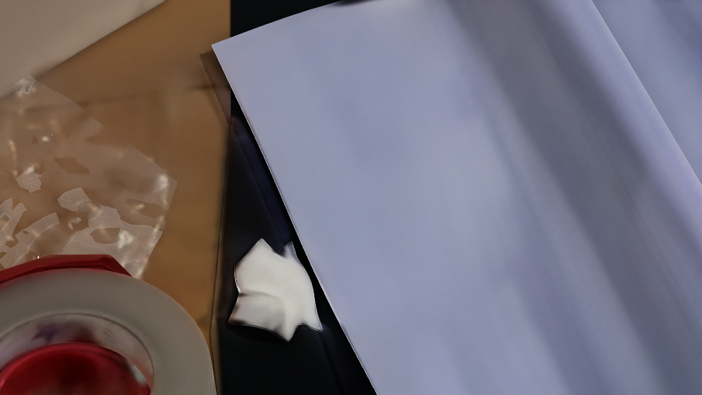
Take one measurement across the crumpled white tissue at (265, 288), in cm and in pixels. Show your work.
True size ≈ 3.7 cm
Edges: (236, 285), (314, 294)
Apparent size = √((314 − 236)² + (294 − 285)²) = 79 px
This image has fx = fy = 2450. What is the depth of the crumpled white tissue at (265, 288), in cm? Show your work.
Depth = focal length × true size / apparent size = 2450 × 3.7 / 79 = 114.7 cm
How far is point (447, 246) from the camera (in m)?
1.147
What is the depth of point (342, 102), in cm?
120.2
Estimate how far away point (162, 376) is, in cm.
104.2
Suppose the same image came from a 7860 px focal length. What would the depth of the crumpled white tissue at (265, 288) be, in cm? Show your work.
Depth = focal length × true size / apparent size = 7860 × 3.7 / 79 = 368.1 cm
